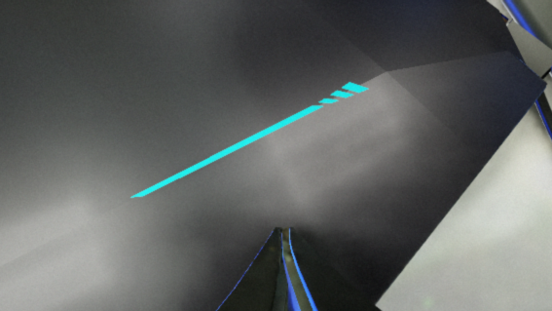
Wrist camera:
side-to-side offset of the surface at (x=489, y=63) from fingertips right: 7.8 centimeters
Work out how much the end effector should move sideways and vertically to point at the surface at (x=525, y=3). right: 11.3 centimeters, up: 6.5 centimeters
Along the gripper's pointing direction, how far is the fingertip plane from the surface at (x=525, y=3)? 9.0 centimeters
Determine the axial distance between the fingertips and the surface at (x=489, y=63). 4.9 centimeters
To point my fingers straight at the surface at (x=489, y=63), up or down in my image? up
